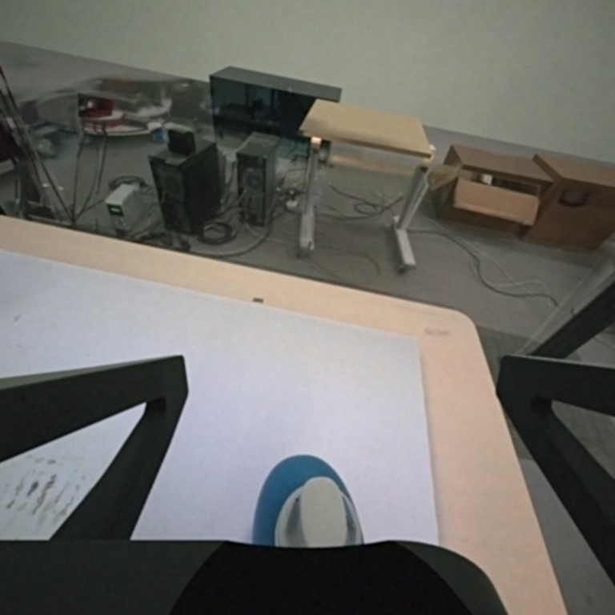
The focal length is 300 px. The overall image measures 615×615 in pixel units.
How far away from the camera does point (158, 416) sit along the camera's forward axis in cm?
8.0

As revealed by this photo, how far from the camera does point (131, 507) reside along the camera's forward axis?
0.219ft

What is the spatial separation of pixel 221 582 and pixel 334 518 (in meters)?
0.117

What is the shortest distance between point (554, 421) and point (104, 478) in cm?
11.2

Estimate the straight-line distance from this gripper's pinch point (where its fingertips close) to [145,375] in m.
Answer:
0.055

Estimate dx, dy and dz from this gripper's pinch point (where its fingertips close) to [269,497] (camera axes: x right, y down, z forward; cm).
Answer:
(-2.9, 6.8, 4.5)

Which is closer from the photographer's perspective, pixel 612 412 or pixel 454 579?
pixel 454 579

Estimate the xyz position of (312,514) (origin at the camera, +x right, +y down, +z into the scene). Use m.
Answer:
(0.002, 0.077, 0.111)

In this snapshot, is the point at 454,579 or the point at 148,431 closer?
the point at 454,579

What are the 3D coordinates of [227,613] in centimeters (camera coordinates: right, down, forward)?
(-0.4, 1.6, 1.5)

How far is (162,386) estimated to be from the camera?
79mm

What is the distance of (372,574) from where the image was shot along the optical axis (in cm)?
1.5

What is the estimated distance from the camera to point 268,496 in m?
0.141

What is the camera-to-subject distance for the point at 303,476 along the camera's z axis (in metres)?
0.144

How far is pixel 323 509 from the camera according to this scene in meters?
0.113

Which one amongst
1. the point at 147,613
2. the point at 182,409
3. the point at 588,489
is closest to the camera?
the point at 147,613

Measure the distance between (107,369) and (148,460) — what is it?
2.9 cm

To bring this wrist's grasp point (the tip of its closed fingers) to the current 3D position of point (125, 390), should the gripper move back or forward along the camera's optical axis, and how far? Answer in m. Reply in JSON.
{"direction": "back", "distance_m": 0.031}

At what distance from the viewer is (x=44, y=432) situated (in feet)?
0.149

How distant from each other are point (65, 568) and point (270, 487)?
15.2 cm

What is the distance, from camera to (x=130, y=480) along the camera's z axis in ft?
0.220

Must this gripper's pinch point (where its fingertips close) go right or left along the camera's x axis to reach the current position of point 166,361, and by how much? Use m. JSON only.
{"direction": "left", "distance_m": 0.049}

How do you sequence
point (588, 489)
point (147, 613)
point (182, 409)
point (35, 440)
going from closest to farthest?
point (147, 613)
point (35, 440)
point (588, 489)
point (182, 409)

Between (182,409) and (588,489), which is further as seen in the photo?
(182,409)

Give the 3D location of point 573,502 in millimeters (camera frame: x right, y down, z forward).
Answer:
(62, 45, 69)
